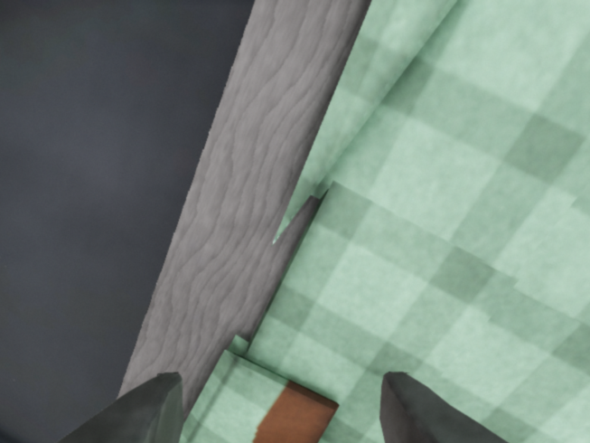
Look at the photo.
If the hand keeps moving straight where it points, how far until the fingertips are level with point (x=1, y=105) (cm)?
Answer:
21.3 centimeters.
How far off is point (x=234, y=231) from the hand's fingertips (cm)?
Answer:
8.3 centimeters.
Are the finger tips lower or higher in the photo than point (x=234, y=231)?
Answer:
Lower.
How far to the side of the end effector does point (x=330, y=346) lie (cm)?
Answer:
Right 1.6 centimeters.
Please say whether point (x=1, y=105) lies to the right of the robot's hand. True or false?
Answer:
False.
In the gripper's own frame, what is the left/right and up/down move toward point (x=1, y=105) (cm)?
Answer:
Left 16.2 centimeters / up 3.8 centimeters.
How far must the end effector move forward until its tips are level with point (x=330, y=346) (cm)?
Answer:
6.9 centimeters.
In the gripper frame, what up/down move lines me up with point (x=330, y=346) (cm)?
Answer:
Down 3.1 centimeters.
